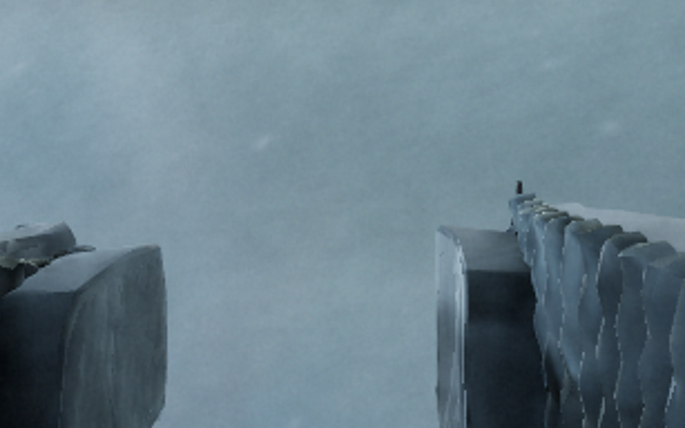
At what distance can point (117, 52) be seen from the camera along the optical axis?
385 millimetres

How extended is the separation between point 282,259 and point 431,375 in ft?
0.180

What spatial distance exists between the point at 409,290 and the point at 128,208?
0.307ft

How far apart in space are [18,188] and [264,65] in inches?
2.83

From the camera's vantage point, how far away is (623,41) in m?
0.278

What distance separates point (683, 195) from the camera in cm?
23.8

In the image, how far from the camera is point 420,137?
288 millimetres

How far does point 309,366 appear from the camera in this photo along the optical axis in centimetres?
25.3

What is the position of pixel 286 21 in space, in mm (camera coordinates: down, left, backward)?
(-50, 14, -352)

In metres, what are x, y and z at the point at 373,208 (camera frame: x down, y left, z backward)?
(-0.001, -0.006, -0.278)

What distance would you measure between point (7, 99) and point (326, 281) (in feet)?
0.541

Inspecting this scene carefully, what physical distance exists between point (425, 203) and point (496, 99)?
3.0 centimetres

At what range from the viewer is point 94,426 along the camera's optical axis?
74 millimetres

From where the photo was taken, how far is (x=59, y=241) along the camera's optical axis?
0.086 metres

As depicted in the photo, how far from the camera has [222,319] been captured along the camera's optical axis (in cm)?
27.6

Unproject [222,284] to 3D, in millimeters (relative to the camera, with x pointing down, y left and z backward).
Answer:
(14, 25, -284)

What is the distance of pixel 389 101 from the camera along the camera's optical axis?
0.303 metres
